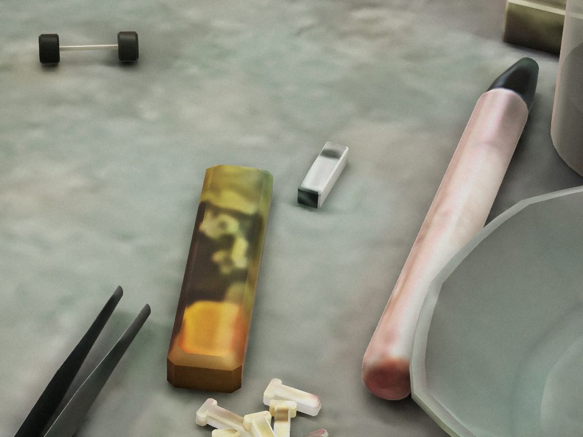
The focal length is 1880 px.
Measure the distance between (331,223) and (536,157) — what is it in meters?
0.065

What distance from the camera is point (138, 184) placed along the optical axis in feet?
1.668

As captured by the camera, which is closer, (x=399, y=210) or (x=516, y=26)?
(x=399, y=210)

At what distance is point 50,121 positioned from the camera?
0.527m

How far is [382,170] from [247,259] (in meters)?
0.061

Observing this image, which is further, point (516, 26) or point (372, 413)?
point (516, 26)

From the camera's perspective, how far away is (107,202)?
1.649ft

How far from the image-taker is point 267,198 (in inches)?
19.42

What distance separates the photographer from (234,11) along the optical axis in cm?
57.1

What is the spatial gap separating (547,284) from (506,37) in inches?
4.66

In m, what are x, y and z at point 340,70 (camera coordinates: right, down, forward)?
(0.014, -0.043, 0.551)

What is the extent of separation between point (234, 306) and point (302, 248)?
0.038 metres

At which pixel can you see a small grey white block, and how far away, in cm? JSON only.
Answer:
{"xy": [329, 155], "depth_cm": 51.3}

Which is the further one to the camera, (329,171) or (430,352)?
(329,171)

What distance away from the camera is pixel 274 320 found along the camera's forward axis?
471 mm

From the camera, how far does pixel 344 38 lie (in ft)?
1.846

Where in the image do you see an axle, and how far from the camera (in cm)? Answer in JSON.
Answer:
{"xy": [127, 53], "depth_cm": 54.4}

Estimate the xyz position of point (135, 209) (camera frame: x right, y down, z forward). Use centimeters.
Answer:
(-4.2, -0.2, 50.1)

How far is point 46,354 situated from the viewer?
1.509 ft

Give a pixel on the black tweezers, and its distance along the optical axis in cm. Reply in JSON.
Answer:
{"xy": [44, 403], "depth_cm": 43.5}
